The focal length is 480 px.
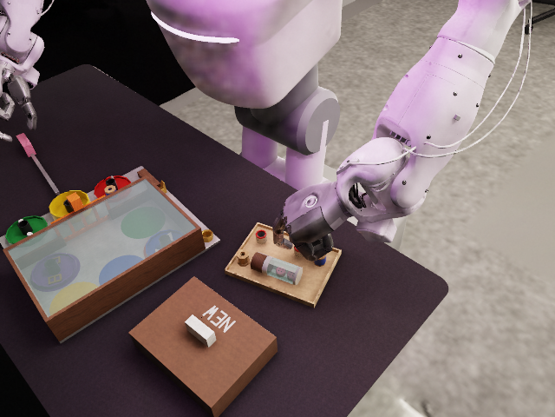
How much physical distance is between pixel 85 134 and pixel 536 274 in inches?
60.71

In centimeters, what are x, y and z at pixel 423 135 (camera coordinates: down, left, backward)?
(-9.2, -18.4, -60.4)

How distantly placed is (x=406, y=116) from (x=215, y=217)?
1.460 feet

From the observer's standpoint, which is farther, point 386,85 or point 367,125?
point 386,85

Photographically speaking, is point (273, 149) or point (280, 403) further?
point (273, 149)

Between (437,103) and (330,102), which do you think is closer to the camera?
(437,103)

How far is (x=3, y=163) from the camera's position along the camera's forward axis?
3.548 feet

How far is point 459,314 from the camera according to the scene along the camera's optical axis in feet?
5.249

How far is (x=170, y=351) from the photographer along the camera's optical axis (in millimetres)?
689

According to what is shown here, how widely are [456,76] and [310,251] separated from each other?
0.317 m

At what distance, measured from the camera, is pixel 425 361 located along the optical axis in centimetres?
148.6

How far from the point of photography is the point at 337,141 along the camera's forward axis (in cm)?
227.1

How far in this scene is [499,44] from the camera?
0.599m

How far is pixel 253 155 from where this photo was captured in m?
1.328

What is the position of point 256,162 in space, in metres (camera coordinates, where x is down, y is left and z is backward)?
(-0.127, 0.059, -1.340)

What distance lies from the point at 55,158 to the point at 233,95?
44.1 centimetres

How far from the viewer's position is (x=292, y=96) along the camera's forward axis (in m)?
1.092
